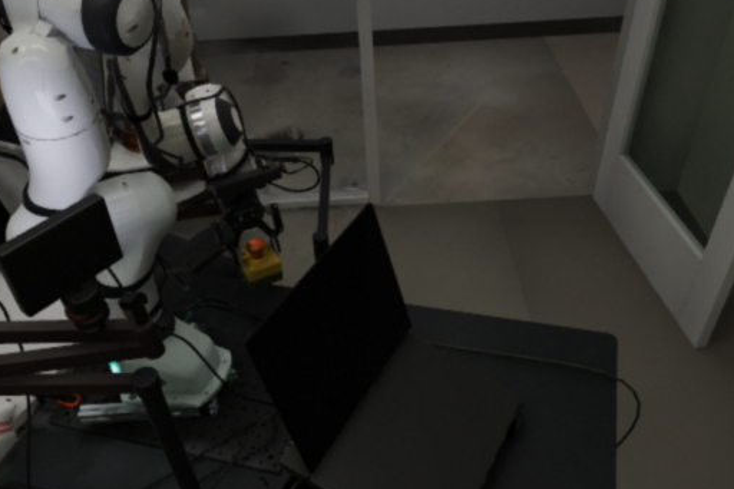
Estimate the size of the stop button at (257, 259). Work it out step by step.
True size ≈ 9.8 cm
Opposite edges: (248, 241), (269, 283)
Apparent size = √((269 − 248)² + (283 − 241)²) = 47 px
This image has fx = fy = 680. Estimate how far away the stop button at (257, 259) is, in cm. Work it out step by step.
Distance from the camera = focal length × true size / apparent size = 680 × 9.8 / 47 = 141.8 cm
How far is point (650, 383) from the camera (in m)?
2.238
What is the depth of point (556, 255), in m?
2.731
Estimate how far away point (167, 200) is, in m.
1.064
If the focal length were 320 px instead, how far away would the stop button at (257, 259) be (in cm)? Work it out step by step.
Distance from the camera = focal length × true size / apparent size = 320 × 9.8 / 47 = 66.7 cm
